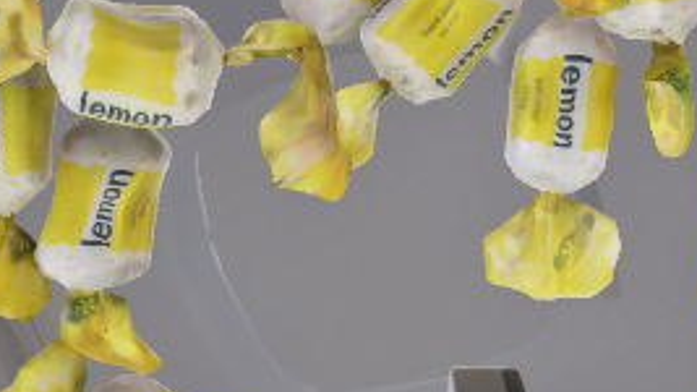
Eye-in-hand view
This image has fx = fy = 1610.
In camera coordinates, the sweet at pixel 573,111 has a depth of 23.1 cm.
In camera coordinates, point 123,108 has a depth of 22.4 cm.
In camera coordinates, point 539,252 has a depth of 23.7 cm.
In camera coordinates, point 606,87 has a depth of 23.1 cm.
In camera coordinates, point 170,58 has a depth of 22.3 cm.
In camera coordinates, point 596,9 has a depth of 22.4 cm.
